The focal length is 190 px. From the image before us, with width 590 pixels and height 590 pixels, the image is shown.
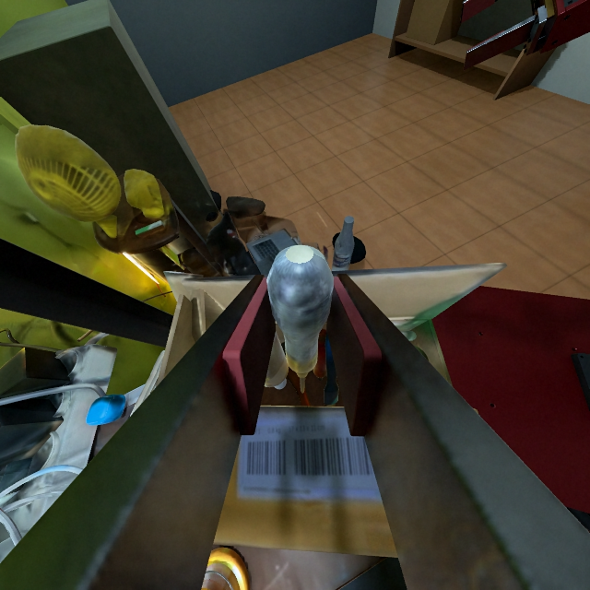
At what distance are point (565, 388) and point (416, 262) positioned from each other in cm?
72.9

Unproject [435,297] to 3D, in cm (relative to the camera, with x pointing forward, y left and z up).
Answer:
(11.3, -8.4, -0.1)

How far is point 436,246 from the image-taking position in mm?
1110

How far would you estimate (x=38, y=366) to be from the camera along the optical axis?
0.218 m

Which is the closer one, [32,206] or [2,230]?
[2,230]

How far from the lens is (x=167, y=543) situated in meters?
0.019

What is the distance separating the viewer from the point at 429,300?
11.6cm

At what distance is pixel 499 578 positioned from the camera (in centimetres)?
1.3

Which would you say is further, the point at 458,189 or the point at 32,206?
the point at 458,189

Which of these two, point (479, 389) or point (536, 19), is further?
point (479, 389)

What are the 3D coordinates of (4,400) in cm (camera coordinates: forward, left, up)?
(18.8, 29.1, -10.6)

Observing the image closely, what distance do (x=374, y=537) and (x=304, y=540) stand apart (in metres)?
0.038

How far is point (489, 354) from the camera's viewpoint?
1.803ft

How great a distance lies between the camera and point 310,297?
52 millimetres

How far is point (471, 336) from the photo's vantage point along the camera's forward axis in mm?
576

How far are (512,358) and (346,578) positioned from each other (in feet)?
2.268

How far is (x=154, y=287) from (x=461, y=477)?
1114 mm
